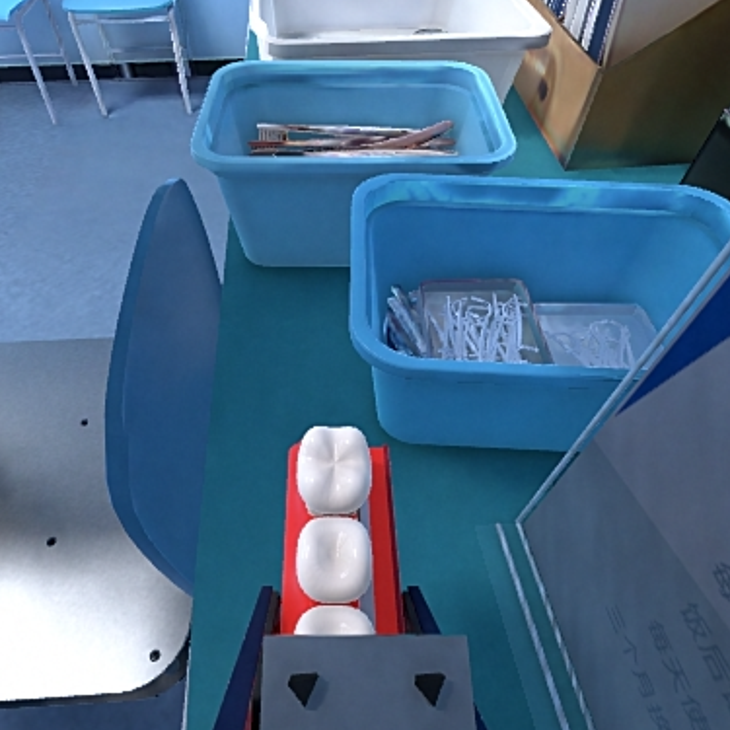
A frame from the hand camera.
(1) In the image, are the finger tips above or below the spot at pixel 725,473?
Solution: below
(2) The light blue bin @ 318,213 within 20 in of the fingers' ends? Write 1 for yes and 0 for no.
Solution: 1
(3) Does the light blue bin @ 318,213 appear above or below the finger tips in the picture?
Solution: above
